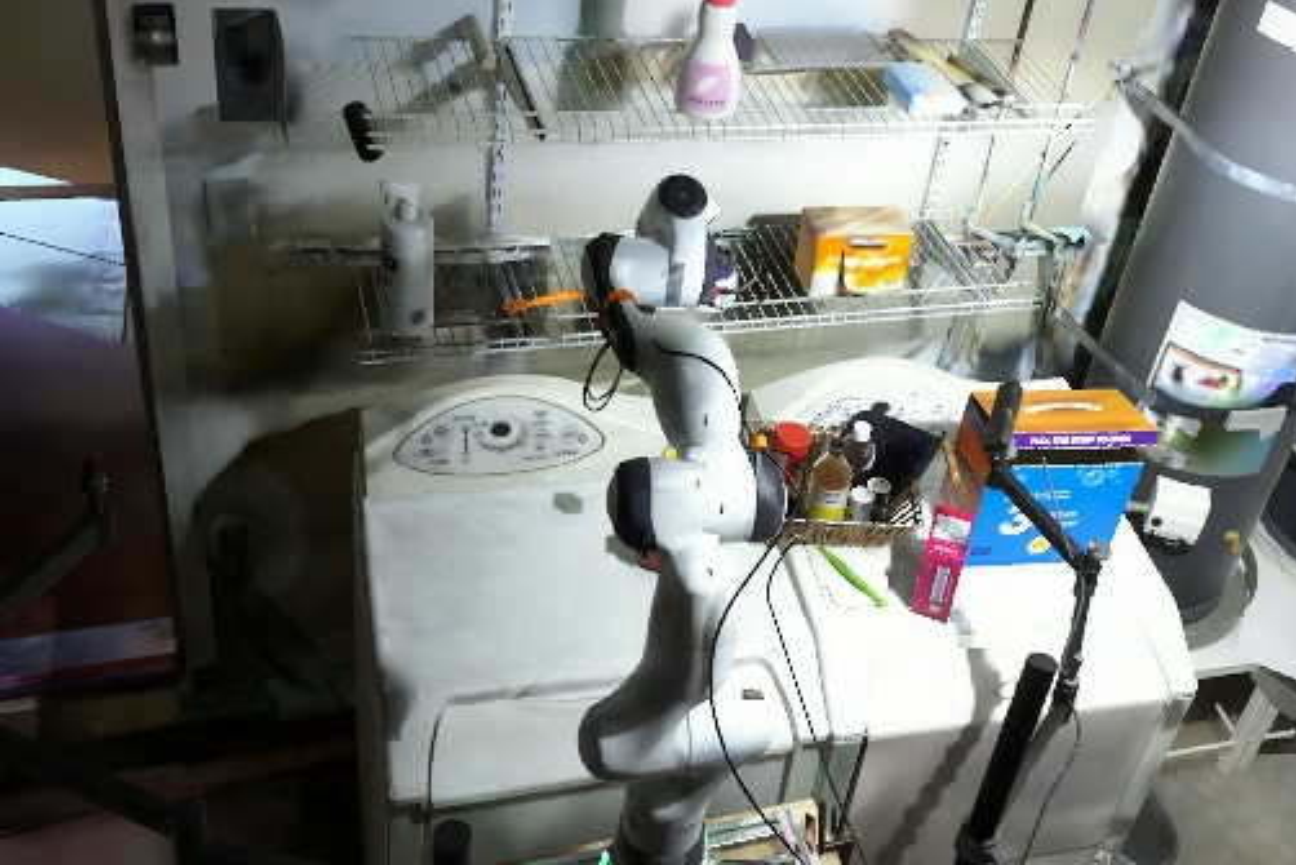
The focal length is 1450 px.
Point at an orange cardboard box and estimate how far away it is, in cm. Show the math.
Pixel: (848, 264)
Edges: (795, 251), (911, 251)
Span in pixels = 911 - 795 = 116 px
Physical span ≈ 21.0 cm
Depth = focal length × physical span / span in pixels = 1450 × 21.0 / 116 = 262.5 cm
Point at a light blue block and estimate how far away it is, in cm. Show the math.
Pixel: (941, 91)
Edges: (888, 87), (957, 87)
Span in pixels = 957 - 888 = 69 px
Physical span ≈ 11.8 cm
Depth = focal length × physical span / span in pixels = 1450 × 11.8 / 69 = 248.0 cm
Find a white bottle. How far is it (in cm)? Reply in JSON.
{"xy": [396, 293], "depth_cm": 226.0}
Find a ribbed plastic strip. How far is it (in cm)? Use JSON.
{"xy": [476, 249], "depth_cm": 249.2}
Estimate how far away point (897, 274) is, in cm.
260.7
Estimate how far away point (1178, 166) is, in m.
2.740
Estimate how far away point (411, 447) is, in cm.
244.7
